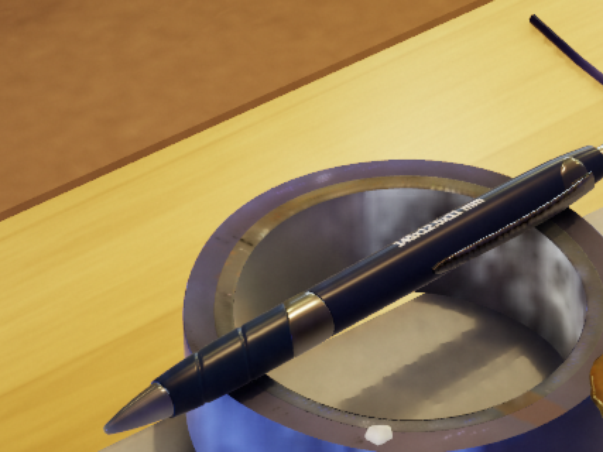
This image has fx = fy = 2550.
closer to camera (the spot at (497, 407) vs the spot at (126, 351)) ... the spot at (497, 407)
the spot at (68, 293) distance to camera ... 6 ft
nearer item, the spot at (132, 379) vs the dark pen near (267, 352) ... the dark pen near (267, 352)
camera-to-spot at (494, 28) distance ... 6 ft
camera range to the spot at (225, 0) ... 7 ft
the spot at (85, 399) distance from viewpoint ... 5 ft
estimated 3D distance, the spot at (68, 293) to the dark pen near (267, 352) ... 4 ft
